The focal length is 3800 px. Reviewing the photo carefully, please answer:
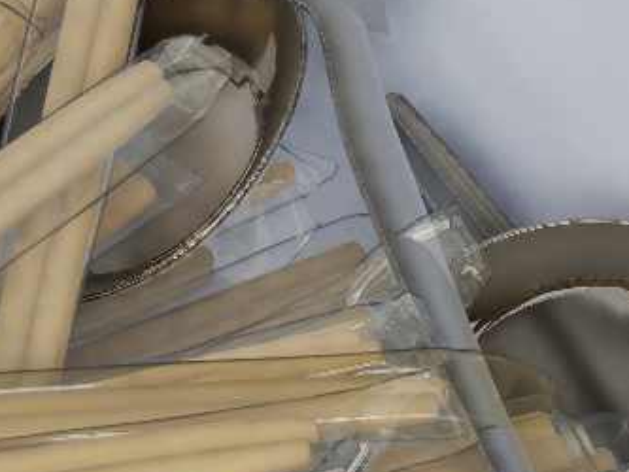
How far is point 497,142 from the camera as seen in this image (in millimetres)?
570

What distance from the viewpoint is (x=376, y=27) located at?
0.56 m

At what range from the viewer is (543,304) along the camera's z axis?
1.762ft

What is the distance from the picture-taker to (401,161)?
534 millimetres

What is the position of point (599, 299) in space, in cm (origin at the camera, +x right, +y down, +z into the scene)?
(4.0, 0.9, 53.4)

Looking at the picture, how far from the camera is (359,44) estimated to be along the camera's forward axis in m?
0.55

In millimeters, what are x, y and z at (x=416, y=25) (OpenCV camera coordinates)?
(15, -32, 581)

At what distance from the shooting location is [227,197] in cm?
55.0

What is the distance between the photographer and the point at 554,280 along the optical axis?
1.757 feet

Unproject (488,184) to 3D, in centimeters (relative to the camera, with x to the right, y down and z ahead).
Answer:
(2.6, -0.8, 57.5)

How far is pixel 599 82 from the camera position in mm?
539

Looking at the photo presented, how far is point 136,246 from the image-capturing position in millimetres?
553
